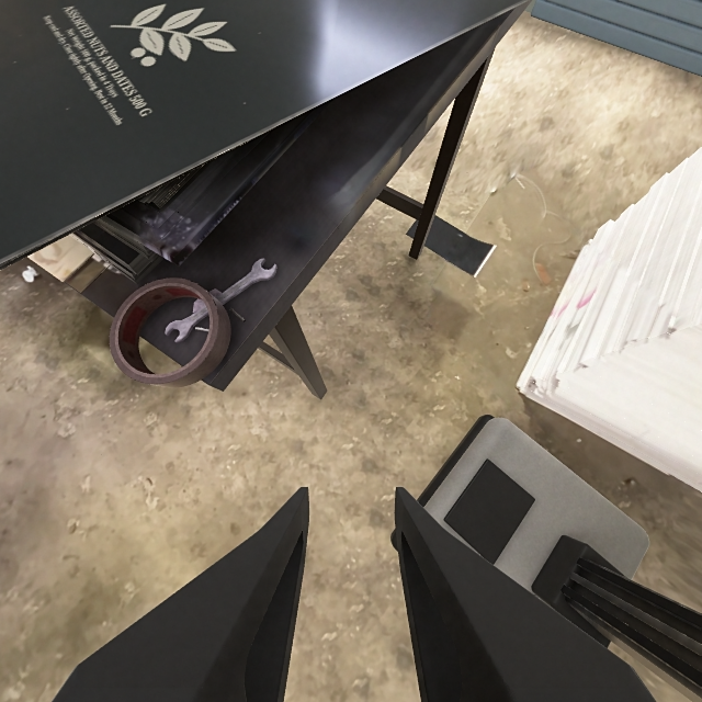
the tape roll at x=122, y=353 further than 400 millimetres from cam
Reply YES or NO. NO
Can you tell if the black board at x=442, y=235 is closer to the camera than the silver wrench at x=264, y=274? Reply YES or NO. NO
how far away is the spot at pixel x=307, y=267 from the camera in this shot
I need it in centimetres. approx. 30.7 centimetres
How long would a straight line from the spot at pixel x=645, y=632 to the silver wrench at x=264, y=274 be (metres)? approx. 0.797 metres
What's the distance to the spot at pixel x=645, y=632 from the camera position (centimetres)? approx. 48.6 centimetres
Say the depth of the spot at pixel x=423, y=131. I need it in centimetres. approx. 38.6 centimetres
